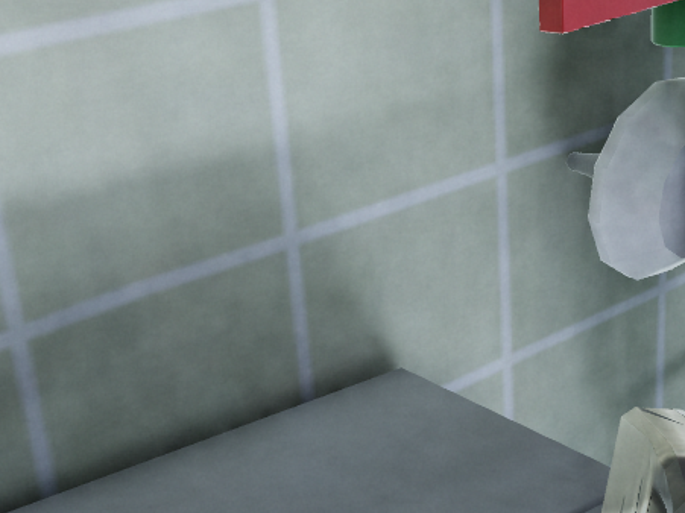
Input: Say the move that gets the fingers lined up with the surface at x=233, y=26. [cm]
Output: Slide 4.7 cm left and 3.6 cm up.
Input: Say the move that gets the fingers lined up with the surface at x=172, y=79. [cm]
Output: Slide 5.6 cm left and 2.9 cm up.
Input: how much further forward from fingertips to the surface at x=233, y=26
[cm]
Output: I'd say 6.1 cm.
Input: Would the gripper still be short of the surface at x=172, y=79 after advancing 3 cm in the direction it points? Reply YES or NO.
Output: YES
